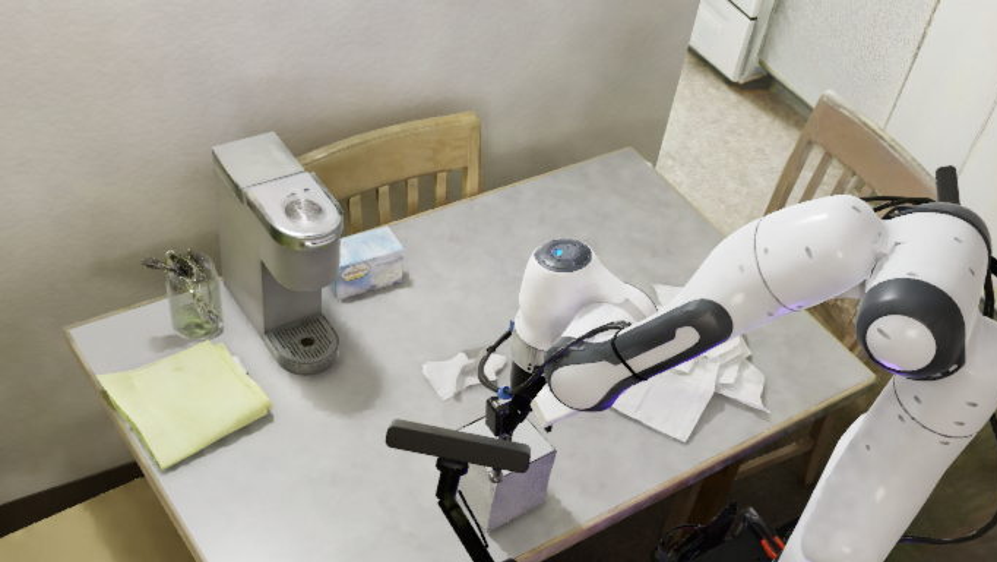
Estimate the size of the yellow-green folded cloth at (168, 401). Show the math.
Real span ~ 20.0 cm
Edges: (128, 423), (241, 363)
Span in pixels = sqrt((241 - 128)**2 + (423 - 363)**2) = 128 px
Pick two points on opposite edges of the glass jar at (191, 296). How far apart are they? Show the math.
Real span ~ 8.2 cm
Edges: (168, 298), (220, 294)
Span in pixels = sqrt((220 - 168)**2 + (298 - 294)**2) = 52 px
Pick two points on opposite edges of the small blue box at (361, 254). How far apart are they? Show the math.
Real span ~ 10.2 cm
Edges: (356, 234), (372, 290)
Span in pixels = sqrt((372 - 356)**2 + (290 - 234)**2) = 58 px
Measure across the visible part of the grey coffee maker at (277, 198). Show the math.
Real span ~ 31.3 cm
Edges: (272, 131), (289, 324)
Span in pixels = sqrt((289 - 272)**2 + (324 - 131)**2) = 194 px
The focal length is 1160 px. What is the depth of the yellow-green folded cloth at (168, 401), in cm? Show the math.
Distance from the camera = focal length * real span / span in pixels = 1160 * 20.0 / 128 = 181.2 cm
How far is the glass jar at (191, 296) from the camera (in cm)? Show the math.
Distance from the camera = focal length * real span / span in pixels = 1160 * 8.2 / 52 = 182.9 cm
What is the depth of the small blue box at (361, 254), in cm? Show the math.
Distance from the camera = focal length * real span / span in pixels = 1160 * 10.2 / 58 = 204.0 cm
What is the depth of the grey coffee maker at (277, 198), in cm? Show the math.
Distance from the camera = focal length * real span / span in pixels = 1160 * 31.3 / 194 = 187.2 cm
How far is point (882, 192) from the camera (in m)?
2.431
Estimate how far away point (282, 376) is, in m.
1.913
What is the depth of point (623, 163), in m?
2.436
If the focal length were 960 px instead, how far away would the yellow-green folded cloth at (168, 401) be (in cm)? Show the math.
Distance from the camera = focal length * real span / span in pixels = 960 * 20.0 / 128 = 150.0 cm
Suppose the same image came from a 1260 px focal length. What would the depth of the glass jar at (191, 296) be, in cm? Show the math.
Distance from the camera = focal length * real span / span in pixels = 1260 * 8.2 / 52 = 198.7 cm
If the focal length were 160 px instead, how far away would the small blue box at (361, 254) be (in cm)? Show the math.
Distance from the camera = focal length * real span / span in pixels = 160 * 10.2 / 58 = 28.1 cm
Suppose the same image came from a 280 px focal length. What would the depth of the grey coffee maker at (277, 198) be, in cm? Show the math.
Distance from the camera = focal length * real span / span in pixels = 280 * 31.3 / 194 = 45.2 cm
